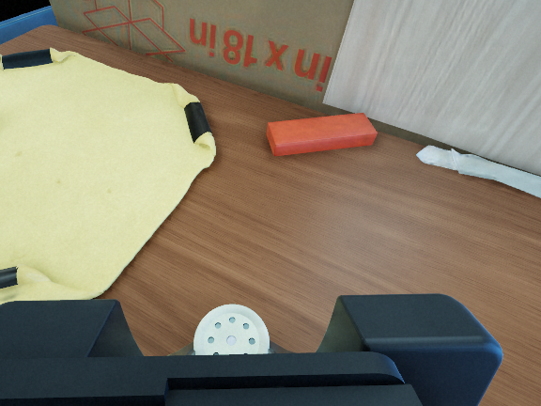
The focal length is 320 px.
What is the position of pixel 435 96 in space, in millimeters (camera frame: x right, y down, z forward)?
(129, -84, 268)

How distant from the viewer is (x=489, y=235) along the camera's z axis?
0.24 metres

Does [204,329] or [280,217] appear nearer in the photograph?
[204,329]

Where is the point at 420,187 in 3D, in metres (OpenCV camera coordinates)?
(0.114, -0.012, 0.259)

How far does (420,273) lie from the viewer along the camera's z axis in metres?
0.21

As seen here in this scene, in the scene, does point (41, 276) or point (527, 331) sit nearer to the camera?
point (41, 276)

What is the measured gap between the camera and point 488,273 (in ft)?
0.71

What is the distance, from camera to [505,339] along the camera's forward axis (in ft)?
0.63

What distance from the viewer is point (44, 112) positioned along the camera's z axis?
0.27 meters

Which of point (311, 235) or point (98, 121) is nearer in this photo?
point (311, 235)

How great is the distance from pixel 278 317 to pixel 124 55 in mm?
329

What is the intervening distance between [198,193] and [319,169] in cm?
9.9

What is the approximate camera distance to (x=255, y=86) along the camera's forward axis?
32.6 centimetres

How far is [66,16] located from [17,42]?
66 millimetres

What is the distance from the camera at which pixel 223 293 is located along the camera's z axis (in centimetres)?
19.0

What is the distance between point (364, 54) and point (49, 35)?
1.203ft

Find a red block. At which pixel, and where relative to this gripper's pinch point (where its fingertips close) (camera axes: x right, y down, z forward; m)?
(326,127), offset (0.066, -0.132, 0.121)

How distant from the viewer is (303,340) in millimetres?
179
